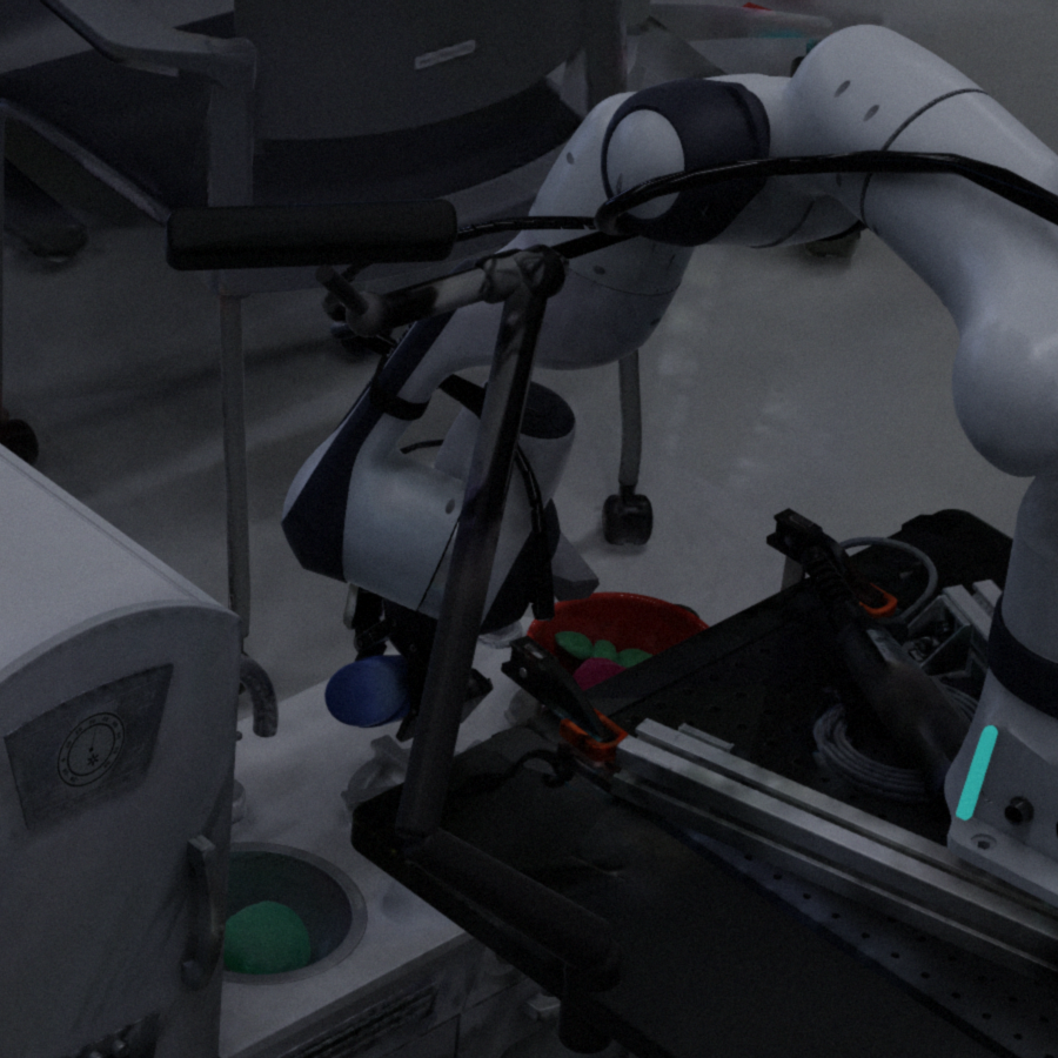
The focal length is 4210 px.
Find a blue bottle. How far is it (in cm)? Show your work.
Pixel: (383, 680)
Edge pixels: (364, 658), (370, 727)
Size in the image = √((370 − 364)² + (727 − 658)²) = 69 px
True size ≈ 5.2 cm
Distance = focal length × true size ÷ size in the image = 4210 × 5.2 ÷ 69 = 317.3 cm
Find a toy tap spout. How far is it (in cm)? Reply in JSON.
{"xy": [253, 684], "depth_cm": 312.0}
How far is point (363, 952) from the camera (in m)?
3.094
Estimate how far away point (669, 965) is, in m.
2.626
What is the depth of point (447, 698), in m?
2.531
